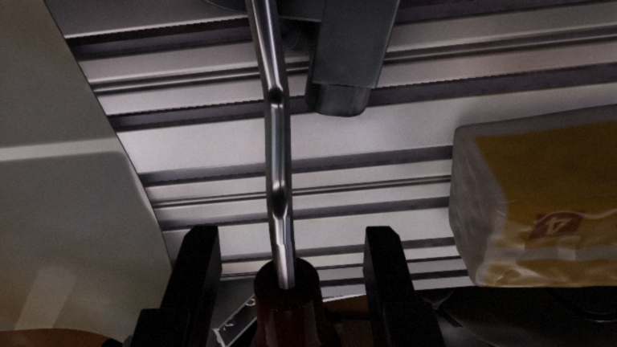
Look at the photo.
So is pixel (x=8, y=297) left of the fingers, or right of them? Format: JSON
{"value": "left"}
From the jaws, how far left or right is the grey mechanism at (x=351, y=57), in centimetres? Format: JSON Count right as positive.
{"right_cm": 2.0}
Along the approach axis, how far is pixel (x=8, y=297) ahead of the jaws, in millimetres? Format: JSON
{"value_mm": 140}
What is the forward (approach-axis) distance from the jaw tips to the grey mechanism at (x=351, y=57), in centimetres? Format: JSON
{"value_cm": 5.5}
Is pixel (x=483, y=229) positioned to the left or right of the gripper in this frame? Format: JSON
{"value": "right"}
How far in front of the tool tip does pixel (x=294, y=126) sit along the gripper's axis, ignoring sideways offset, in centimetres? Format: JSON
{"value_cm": 9.4}
